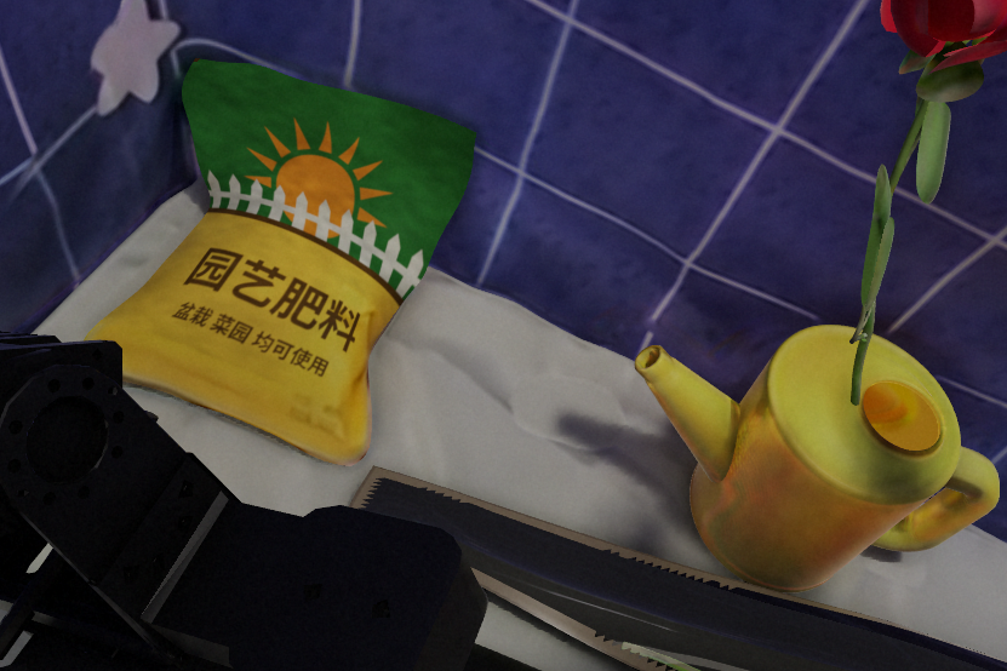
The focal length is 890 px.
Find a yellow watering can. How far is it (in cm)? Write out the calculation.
Location: (759, 471)
Edge pixels: (690, 485), (942, 388)
Apparent span = sqrt((942 - 690)^2 + (485 - 388)^2) = 270 px
Actual span: about 14.0 cm
Depth = focal length * actual span / apparent span = 890 * 14.0 / 270 = 46.1 cm
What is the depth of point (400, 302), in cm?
53.0
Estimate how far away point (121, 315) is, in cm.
48.2
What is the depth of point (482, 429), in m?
0.510
